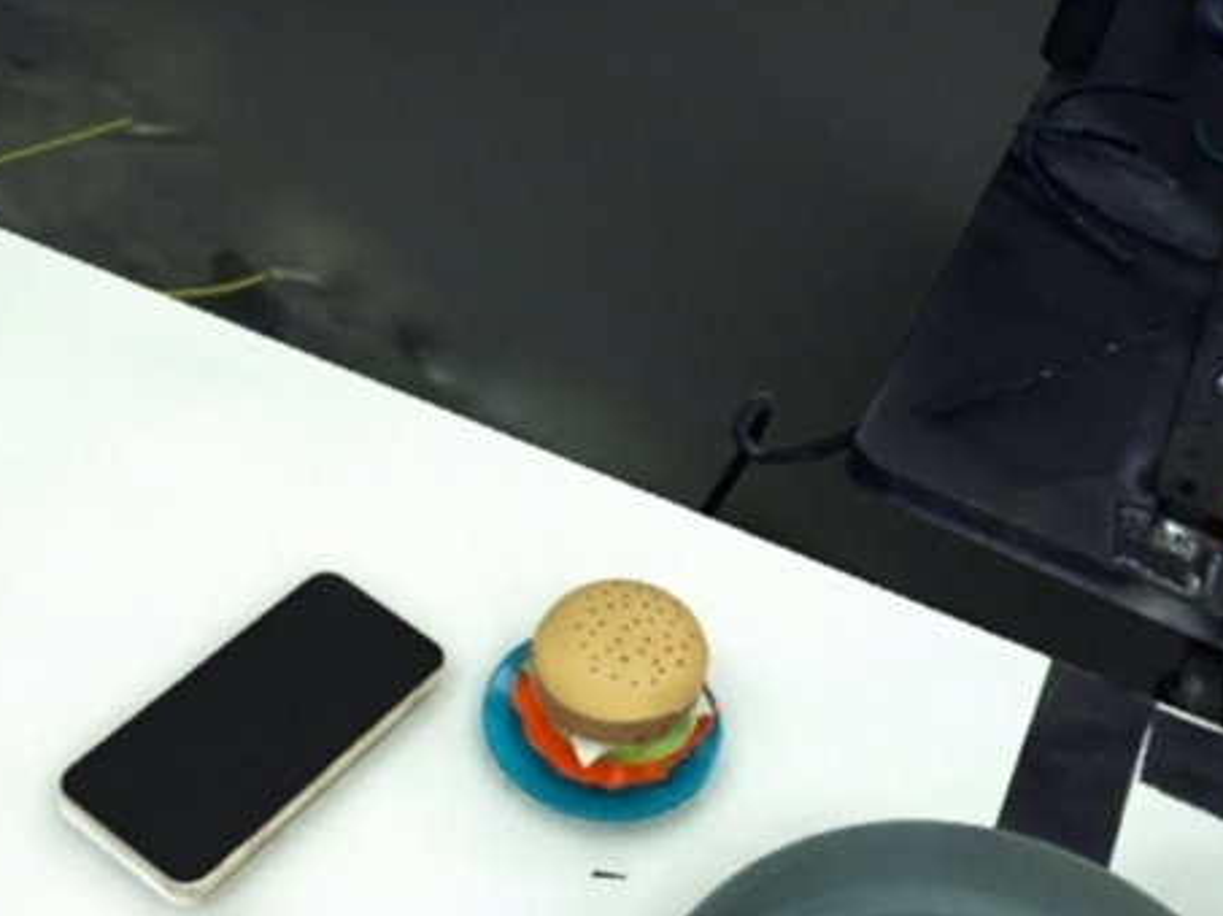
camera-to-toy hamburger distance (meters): 0.699
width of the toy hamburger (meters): 0.082
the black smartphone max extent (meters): 0.149
